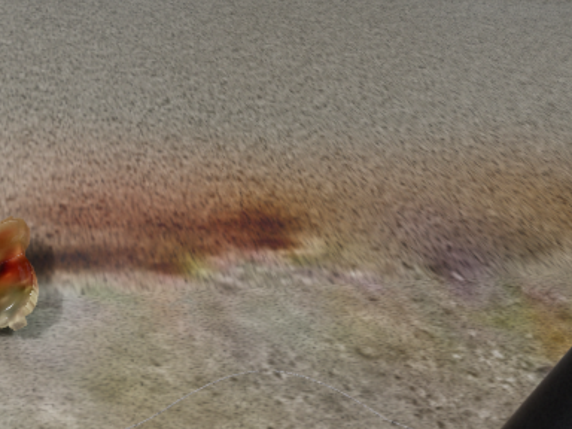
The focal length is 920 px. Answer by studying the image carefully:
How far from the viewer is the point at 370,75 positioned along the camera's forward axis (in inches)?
43.14

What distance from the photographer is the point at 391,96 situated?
104.5 centimetres

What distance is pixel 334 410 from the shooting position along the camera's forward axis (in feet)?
1.84

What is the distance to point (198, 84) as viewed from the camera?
0.99 metres

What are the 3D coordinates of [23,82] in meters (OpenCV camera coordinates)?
(-0.269, -0.135, 0.929)

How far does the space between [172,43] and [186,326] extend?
22.16 inches

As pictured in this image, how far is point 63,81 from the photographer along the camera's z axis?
94.7 centimetres

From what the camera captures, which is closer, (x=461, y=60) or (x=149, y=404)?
(x=149, y=404)

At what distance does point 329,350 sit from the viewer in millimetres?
611

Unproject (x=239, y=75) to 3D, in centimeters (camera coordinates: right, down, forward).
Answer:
(-5.3, -15.7, 103.5)

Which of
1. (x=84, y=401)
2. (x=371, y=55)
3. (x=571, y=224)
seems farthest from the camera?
(x=371, y=55)

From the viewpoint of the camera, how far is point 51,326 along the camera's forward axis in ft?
1.93

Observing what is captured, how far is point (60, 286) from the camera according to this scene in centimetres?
62.9

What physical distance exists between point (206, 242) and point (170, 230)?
0.102ft

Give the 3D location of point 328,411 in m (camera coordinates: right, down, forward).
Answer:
(0.026, 0.120, 0.557)

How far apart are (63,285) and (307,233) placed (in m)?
0.21

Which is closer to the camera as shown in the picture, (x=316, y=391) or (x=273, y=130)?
(x=316, y=391)

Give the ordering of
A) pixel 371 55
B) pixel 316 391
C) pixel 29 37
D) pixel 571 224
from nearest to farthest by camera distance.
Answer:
pixel 316 391 → pixel 571 224 → pixel 29 37 → pixel 371 55

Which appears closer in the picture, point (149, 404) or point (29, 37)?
point (149, 404)

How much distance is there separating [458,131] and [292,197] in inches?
10.45

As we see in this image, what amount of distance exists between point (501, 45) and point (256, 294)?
2.470ft

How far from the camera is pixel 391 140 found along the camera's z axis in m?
0.93

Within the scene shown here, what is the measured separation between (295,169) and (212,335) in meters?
0.28
